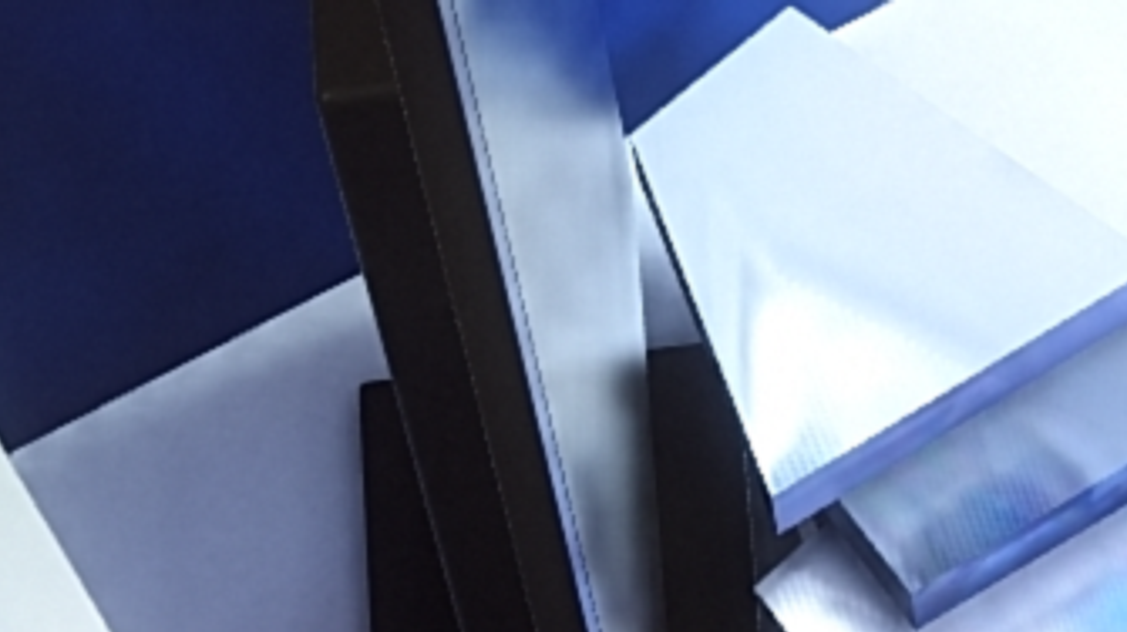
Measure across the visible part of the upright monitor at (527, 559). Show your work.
Real size: about 13.0 cm
Edges: (367, 573), (752, 540)
Apparent size = sqrt((752 - 367)^2 + (573 - 540)^2) = 386 px
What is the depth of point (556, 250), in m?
1.682
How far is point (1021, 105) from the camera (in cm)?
213.2
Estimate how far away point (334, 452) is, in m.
2.082
